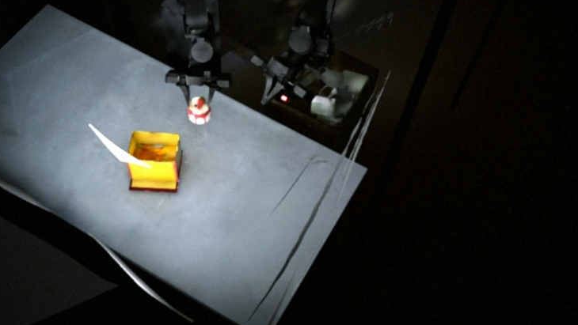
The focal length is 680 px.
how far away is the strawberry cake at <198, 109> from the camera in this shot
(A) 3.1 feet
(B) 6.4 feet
B
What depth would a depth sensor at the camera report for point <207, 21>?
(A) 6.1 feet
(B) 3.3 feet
A
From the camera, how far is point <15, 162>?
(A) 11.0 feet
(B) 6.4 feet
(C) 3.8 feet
B
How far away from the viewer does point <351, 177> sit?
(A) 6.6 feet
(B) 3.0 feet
A
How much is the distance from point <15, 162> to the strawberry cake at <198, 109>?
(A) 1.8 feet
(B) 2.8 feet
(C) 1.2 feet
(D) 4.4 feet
A
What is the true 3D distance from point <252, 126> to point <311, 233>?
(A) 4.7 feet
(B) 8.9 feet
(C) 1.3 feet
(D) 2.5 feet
C
